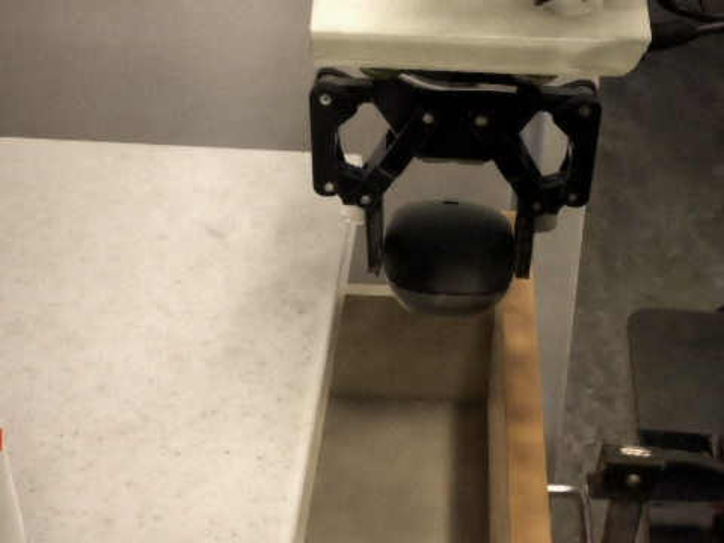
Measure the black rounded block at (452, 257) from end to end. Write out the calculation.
Real span ≈ 6.7 cm
Edges: (383, 257), (514, 257)
Apparent span = 514 - 383 = 131 px
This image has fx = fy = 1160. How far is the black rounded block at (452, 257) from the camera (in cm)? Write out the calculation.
Depth = focal length × real span / apparent span = 1160 × 6.7 / 131 = 59.3 cm
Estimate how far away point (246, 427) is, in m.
0.508
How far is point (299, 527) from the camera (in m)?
0.472
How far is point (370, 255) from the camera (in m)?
0.601
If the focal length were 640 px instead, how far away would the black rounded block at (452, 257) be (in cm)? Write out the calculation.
Depth = focal length × real span / apparent span = 640 × 6.7 / 131 = 32.7 cm
